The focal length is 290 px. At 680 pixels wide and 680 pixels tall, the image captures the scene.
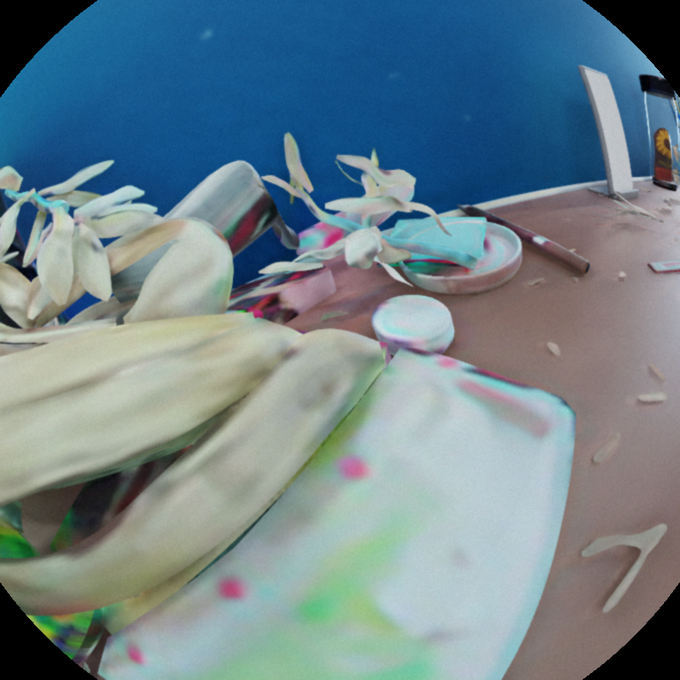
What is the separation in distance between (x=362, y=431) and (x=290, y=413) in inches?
0.99

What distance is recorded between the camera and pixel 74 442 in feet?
0.127

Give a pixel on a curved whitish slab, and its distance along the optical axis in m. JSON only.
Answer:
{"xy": [615, 167], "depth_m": 0.171}

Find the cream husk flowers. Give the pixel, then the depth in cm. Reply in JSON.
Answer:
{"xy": [65, 249], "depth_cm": 7.4}

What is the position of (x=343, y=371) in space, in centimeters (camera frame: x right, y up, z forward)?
(0.1, -0.9, 8.3)

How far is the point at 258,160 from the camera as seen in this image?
180 mm

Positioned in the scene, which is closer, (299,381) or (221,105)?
(299,381)

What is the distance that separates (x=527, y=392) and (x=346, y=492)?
2.60 inches

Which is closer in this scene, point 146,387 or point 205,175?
point 146,387

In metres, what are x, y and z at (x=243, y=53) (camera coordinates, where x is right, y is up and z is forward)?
(-0.072, 0.211, 0.128)

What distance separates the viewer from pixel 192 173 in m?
0.172

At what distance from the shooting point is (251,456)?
0.183 ft

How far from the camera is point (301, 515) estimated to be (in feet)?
0.216

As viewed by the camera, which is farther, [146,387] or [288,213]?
[288,213]

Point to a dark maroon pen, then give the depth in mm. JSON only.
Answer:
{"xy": [565, 253], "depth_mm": 123}

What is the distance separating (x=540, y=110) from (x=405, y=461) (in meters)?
0.358

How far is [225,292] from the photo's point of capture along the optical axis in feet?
0.293

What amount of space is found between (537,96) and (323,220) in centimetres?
28.7

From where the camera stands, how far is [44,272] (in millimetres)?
67

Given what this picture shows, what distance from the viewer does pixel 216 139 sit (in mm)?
163
